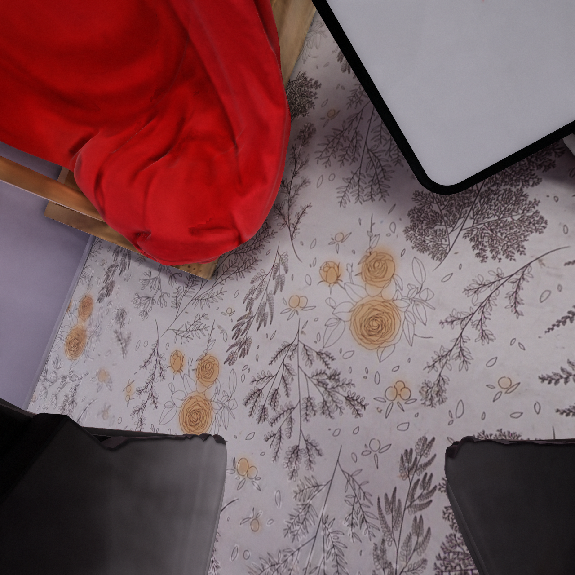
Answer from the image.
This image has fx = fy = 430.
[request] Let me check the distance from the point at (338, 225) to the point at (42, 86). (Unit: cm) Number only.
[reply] 29.1
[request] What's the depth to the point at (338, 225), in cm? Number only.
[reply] 35.5
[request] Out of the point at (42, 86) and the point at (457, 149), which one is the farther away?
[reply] point at (42, 86)
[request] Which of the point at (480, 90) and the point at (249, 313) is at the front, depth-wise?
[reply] point at (480, 90)
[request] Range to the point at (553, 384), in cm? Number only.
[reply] 25.6
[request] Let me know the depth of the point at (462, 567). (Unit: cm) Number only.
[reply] 25.9
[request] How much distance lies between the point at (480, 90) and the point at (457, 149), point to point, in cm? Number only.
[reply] 3.2
